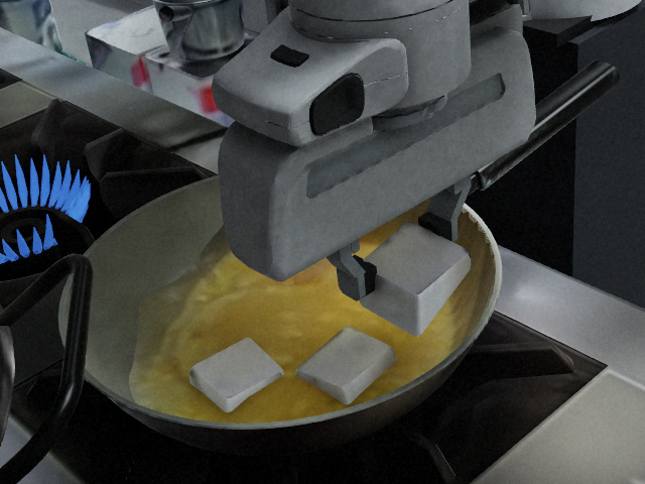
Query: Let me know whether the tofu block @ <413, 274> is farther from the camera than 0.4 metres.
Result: yep
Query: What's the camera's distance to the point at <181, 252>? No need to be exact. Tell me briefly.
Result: The depth is 0.79 metres.
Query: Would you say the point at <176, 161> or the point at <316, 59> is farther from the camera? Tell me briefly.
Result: Looks like the point at <176, 161>.
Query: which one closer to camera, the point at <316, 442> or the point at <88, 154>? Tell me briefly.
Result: That would be the point at <316, 442>.
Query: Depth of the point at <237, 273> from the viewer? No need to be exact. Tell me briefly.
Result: Maybe 0.78 metres.
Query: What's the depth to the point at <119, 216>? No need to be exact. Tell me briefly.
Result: The point at <119, 216> sits about 0.99 metres away.
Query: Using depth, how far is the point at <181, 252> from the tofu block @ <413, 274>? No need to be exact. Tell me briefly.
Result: 0.26 metres
